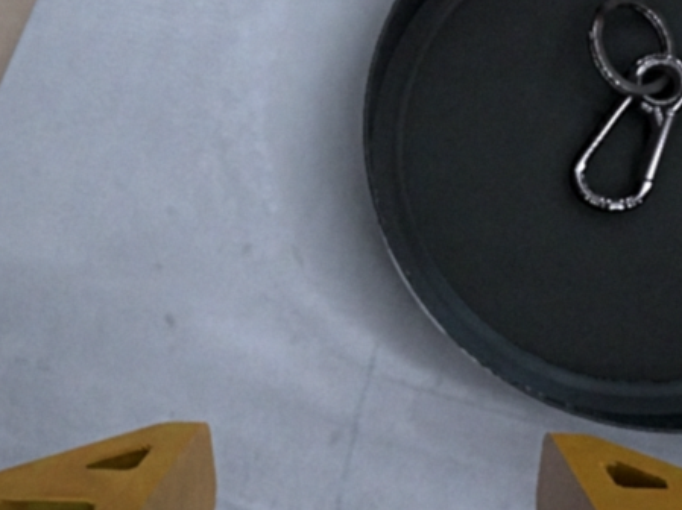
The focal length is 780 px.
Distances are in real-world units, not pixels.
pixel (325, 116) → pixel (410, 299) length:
60 millimetres
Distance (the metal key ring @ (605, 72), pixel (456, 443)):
112 millimetres
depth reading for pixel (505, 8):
227 millimetres
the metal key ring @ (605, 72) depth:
210 millimetres
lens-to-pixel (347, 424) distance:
226 millimetres
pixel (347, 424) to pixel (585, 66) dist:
125 millimetres
